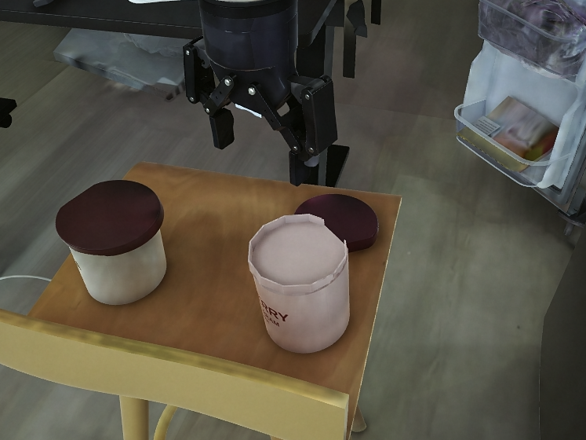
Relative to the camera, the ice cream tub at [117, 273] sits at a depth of 55.2 centimetres.
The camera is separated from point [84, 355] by 42.6 centimetres.
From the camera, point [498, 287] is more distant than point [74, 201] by 81.3 centimetres.
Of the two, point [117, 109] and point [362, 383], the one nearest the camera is point [362, 383].
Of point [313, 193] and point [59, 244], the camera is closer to point [313, 193].
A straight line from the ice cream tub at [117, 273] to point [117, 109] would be 155.7 centimetres long.
